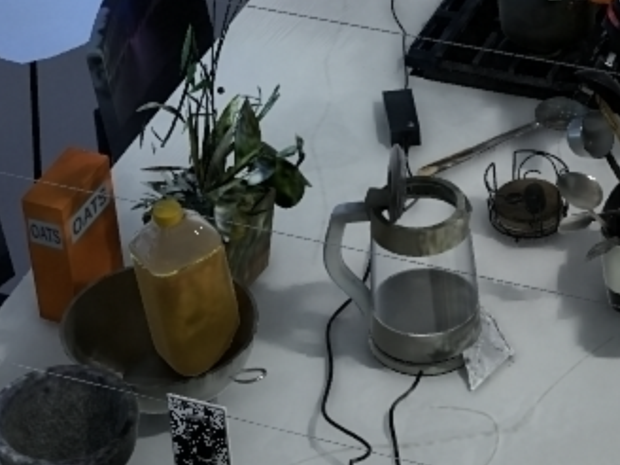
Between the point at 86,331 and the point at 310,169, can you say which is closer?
the point at 86,331

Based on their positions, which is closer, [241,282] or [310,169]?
[241,282]

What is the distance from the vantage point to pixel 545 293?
398.4 cm

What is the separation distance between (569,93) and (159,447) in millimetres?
969

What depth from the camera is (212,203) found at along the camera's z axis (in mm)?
3932

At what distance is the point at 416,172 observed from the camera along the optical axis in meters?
4.22

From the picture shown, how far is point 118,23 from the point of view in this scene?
15.148 feet

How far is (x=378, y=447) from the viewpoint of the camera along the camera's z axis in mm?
3754

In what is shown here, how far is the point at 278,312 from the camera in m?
3.99

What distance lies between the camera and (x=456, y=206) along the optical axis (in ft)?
12.39

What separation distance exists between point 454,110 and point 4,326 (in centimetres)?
80.8

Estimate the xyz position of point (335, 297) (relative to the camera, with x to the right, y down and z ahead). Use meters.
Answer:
(0.036, 0.093, 4.010)

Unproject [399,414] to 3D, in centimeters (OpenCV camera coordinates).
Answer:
(12.1, 24.5, 380.2)

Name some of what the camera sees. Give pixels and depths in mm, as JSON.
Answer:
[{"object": "stone mortar", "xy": [61, 448], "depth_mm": 3718}, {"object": "tall glass kettle", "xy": [430, 333], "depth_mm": 3821}, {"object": "potted plant", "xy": [208, 178], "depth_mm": 3889}, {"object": "oil bottle", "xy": [172, 254], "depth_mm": 3766}, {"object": "flat pale packet", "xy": [492, 343], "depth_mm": 3893}]

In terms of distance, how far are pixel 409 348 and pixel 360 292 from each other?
11.1 centimetres

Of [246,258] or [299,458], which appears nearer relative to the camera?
[299,458]

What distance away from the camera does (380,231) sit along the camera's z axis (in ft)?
12.34

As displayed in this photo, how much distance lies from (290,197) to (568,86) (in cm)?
56.0
